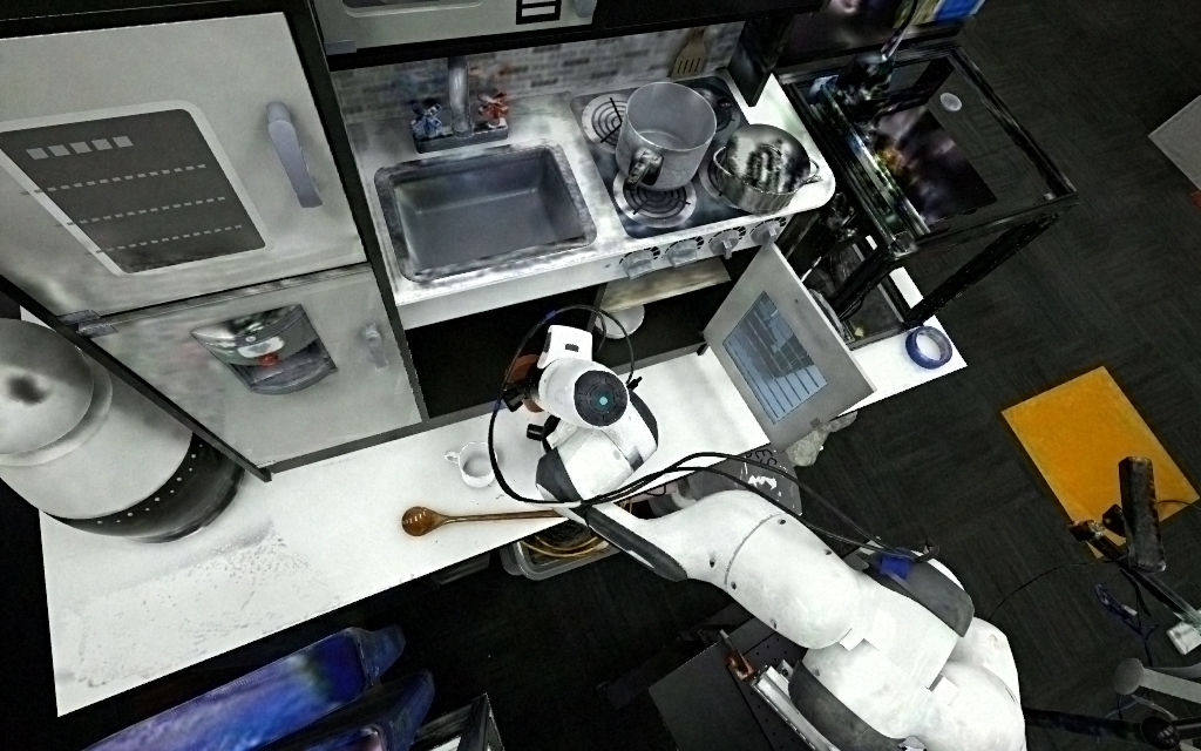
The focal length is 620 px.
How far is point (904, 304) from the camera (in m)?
1.471
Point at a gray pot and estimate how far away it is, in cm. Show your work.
Position in the image: (676, 117)
Edge pixels: (654, 191), (678, 84)
Size in the image = √((678 - 654)² + (191 - 84)²) = 110 px
Physical size ≈ 14.2 cm
Depth = focal length × physical size / size in the image = 620 × 14.2 / 110 = 80.0 cm
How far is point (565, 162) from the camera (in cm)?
85.2
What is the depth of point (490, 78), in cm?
83.7
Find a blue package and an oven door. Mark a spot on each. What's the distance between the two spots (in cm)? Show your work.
Blue package: pixel (316, 676), depth ≈ 88.4 cm
Oven door: pixel (794, 379), depth ≈ 106.9 cm
Offset across the image ≈ 85.4 cm
Depth offset = 106.9 - 88.4 = 18.5 cm
Total distance = √(offset across the image² + depth offset²) = √(85.4² + 18.5²) = 87.4 cm
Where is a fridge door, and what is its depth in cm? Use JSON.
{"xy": [263, 354], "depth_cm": 70.4}
